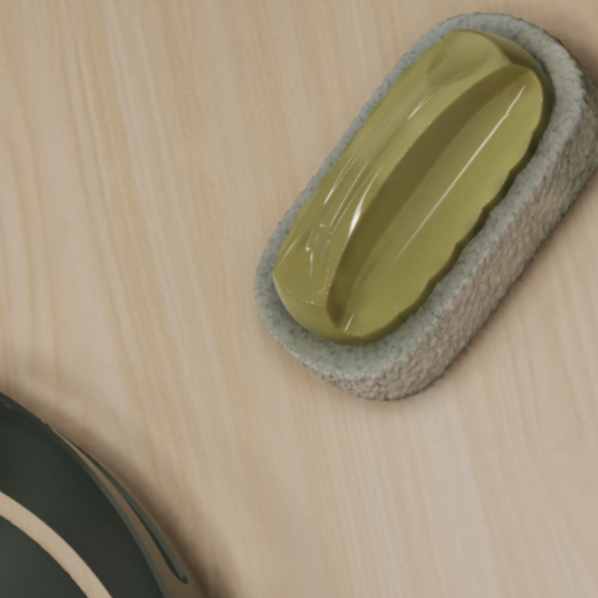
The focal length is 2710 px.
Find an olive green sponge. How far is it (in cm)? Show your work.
Position in the image: (408, 177)
Edge pixels: (310, 370), (555, 36)
Apparent span = sqrt((555 - 310)^2 + (370 - 36)^2) = 414 px
Real span ≈ 13.5 cm
Distance from the camera = focal length * real span / apparent span = 2710 * 13.5 / 414 = 88.4 cm
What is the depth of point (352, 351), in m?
0.872
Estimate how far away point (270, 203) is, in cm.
94.0
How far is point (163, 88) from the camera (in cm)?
98.2
